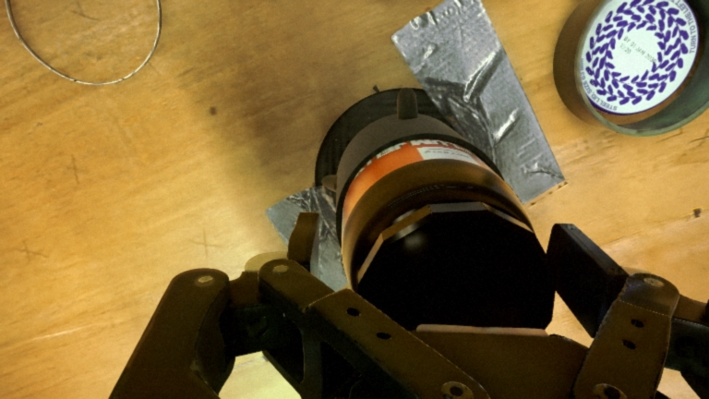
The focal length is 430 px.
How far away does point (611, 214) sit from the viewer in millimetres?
265

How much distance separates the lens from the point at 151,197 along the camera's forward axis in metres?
0.259

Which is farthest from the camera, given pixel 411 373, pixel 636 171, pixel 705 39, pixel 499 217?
pixel 636 171

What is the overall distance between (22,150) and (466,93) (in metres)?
0.257

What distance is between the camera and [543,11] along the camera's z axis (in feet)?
0.746

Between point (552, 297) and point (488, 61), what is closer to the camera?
point (552, 297)

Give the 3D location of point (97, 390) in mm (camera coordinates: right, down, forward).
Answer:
(-183, 135, 305)

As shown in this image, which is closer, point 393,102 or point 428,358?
point 428,358

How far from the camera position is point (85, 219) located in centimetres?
26.3

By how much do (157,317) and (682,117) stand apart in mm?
258

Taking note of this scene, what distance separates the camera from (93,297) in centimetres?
28.1

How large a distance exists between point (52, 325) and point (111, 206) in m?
0.101

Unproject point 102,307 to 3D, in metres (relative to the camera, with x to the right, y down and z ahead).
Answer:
(-0.166, 0.071, 0.283)

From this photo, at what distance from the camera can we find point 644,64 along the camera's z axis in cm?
22.9

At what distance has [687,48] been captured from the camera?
0.226 m

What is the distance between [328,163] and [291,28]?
0.075 meters

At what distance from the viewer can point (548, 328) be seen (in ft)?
0.956
